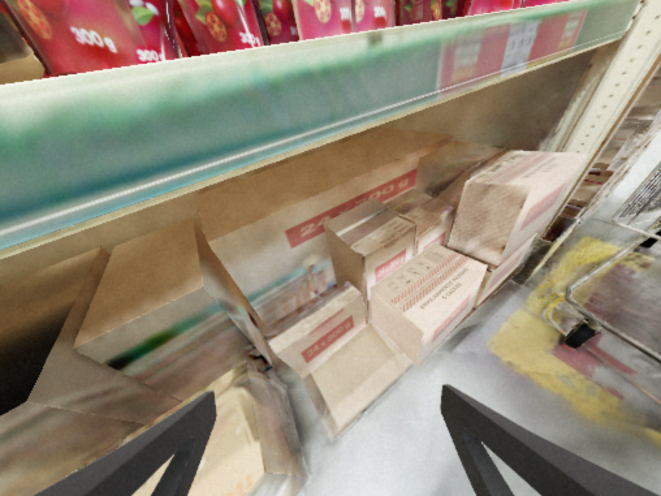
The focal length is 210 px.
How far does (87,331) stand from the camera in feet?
1.489

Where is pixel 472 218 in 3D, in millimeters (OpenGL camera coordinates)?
(417, 88, -596)

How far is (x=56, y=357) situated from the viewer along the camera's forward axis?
0.405 metres

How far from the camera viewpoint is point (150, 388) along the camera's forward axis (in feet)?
1.921

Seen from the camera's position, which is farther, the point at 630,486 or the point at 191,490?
the point at 191,490

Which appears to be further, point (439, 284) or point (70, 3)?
point (439, 284)

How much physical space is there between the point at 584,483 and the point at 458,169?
77.8 centimetres

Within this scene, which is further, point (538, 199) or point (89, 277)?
point (89, 277)

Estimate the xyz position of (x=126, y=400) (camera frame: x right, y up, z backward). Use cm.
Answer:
(-49.2, -36.9, -50.0)

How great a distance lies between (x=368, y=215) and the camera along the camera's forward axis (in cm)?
67.1

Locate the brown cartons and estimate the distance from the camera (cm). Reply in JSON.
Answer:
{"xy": [249, 229], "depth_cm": 57.3}

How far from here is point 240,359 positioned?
27.76 inches

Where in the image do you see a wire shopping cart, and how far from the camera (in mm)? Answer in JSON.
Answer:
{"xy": [578, 332], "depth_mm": 674}

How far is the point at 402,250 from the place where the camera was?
25.41 inches

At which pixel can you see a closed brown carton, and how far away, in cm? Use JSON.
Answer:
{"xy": [449, 290], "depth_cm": 57.6}

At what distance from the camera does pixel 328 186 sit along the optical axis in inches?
26.21

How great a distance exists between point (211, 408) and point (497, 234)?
2.309 feet

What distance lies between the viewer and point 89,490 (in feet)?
0.144

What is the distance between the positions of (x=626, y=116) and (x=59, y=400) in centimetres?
156.2

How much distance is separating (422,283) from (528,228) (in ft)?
1.135
